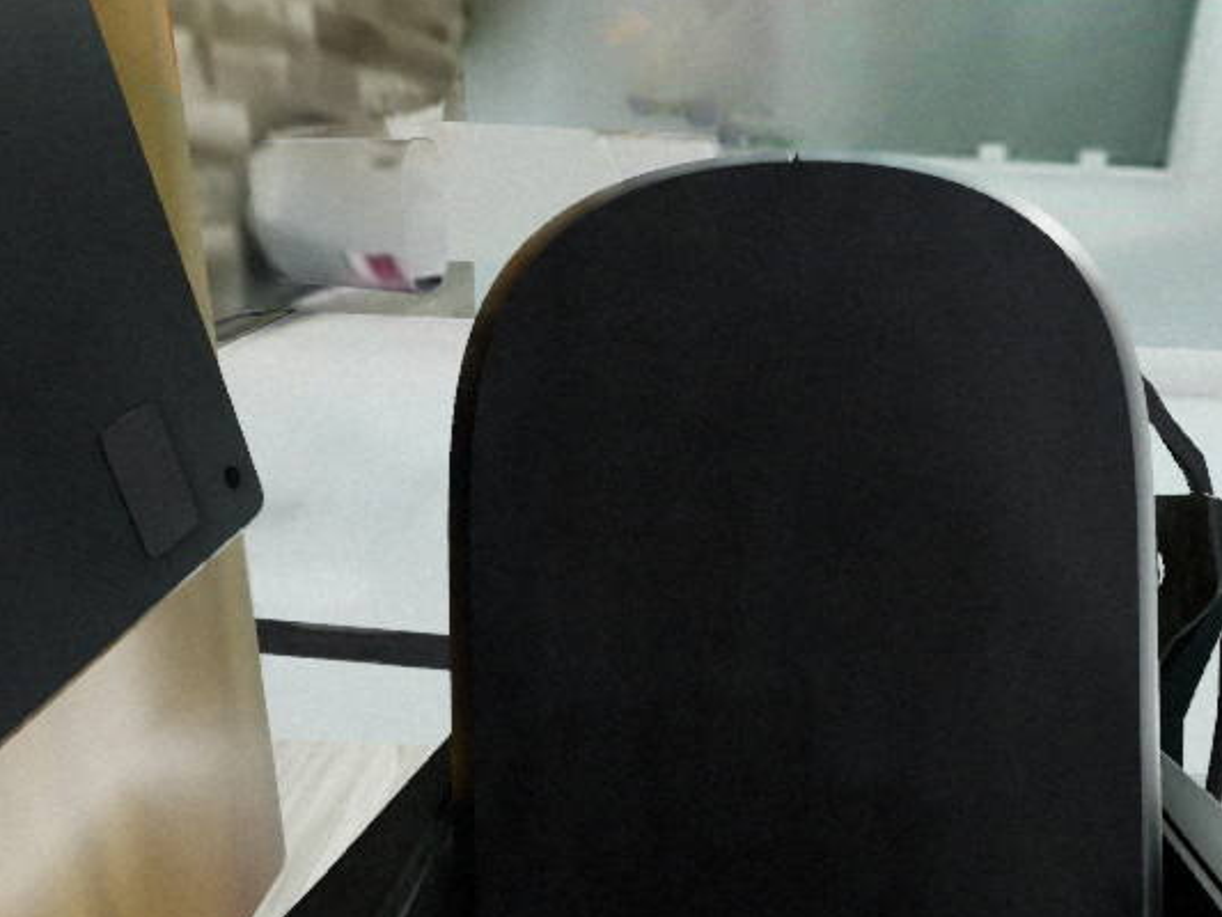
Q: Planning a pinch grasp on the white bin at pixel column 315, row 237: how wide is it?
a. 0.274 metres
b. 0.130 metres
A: a
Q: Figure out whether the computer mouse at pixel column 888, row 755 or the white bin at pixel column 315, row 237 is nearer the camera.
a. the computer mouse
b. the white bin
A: a
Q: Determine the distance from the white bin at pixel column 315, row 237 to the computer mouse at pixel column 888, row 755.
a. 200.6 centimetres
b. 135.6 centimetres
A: a
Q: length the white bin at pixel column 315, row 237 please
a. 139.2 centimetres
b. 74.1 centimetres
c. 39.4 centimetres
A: c
